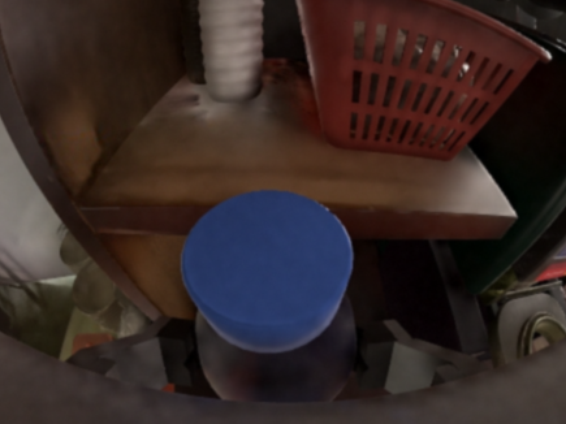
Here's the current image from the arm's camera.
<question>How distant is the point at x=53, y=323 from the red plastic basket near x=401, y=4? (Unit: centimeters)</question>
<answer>~180.8 cm</answer>
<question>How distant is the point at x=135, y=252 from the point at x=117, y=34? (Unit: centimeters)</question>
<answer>~18.3 cm</answer>
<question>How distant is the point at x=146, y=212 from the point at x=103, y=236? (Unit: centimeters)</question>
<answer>~6.0 cm</answer>
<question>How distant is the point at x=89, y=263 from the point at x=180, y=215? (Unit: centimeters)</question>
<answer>~63.1 cm</answer>
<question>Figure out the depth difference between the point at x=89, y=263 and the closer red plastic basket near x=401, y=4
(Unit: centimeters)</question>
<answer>About 47.0 cm further away.</answer>
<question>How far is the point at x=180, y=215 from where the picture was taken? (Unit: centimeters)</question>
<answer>That's 13.6 cm.</answer>
